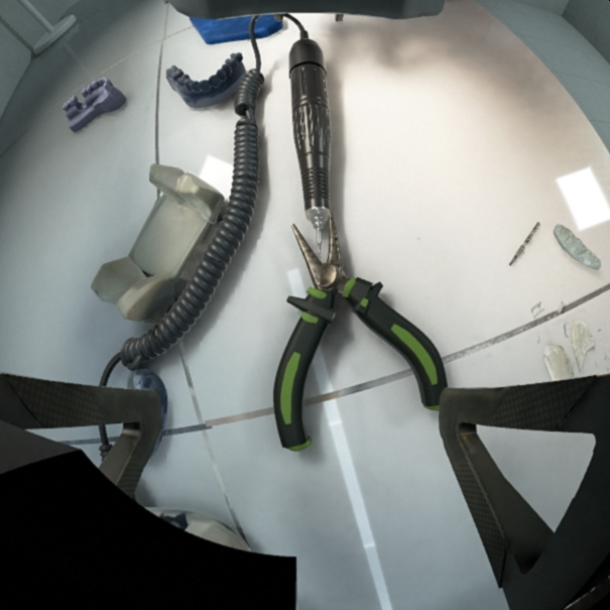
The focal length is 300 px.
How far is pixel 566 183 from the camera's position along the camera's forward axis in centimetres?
14.4

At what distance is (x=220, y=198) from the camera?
15.5cm

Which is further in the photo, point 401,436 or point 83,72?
point 83,72

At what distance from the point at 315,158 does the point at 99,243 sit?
0.15m

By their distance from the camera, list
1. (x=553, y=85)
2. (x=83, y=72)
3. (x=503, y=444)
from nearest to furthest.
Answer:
1. (x=503, y=444)
2. (x=553, y=85)
3. (x=83, y=72)

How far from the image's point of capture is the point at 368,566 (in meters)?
0.12

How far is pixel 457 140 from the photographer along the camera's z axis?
0.16 metres

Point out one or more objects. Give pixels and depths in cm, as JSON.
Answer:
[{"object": "blue-grey dental model", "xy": [213, 90], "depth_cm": 16.4}, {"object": "black micromotor handpiece", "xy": [311, 84], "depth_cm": 14.6}, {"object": "purple-grey dental model", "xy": [98, 98], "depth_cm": 18.0}, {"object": "coiled dark grey cord", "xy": [245, 158], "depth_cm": 15.1}, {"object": "translucent resin scrap", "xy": [557, 368], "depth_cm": 12.5}]

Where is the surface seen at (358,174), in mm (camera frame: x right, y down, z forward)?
(30, -74, 158)

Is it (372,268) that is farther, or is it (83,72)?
(83,72)

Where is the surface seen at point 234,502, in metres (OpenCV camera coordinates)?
(-0.039, 0.109, 0.137)

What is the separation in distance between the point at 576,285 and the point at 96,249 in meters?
0.32

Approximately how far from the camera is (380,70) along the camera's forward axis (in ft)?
0.56

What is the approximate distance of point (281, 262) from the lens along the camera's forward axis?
0.506ft

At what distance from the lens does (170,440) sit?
5.75 inches

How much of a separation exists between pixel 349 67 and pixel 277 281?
17.4 cm

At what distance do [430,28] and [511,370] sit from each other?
0.30 metres

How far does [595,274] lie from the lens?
0.13 metres
